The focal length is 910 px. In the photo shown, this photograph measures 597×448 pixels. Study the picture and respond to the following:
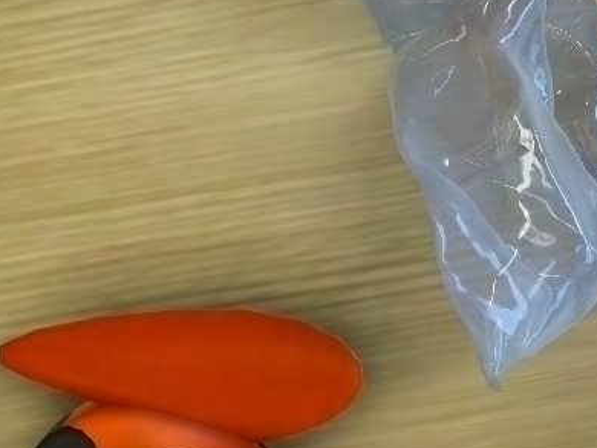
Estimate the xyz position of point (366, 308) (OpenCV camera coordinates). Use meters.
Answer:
(0.023, 0.028, 0.308)

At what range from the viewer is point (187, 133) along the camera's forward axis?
11.93 inches

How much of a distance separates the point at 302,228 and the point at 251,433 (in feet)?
0.239

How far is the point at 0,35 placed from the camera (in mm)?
298

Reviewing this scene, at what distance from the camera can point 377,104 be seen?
309 mm

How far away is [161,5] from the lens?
0.994 ft

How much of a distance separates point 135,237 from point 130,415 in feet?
0.209

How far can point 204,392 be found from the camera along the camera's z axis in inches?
10.47

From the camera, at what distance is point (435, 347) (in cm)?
31.0

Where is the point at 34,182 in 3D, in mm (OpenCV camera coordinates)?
(-87, -14, 298)

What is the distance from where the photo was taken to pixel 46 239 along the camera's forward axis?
0.298 m

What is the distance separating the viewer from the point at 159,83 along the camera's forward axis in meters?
0.302

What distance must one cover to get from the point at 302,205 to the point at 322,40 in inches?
2.14

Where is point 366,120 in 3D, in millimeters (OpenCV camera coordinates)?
(22, -34, 309)

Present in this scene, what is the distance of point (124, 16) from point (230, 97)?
1.69 inches

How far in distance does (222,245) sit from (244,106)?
0.046 metres

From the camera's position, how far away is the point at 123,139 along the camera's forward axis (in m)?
0.301
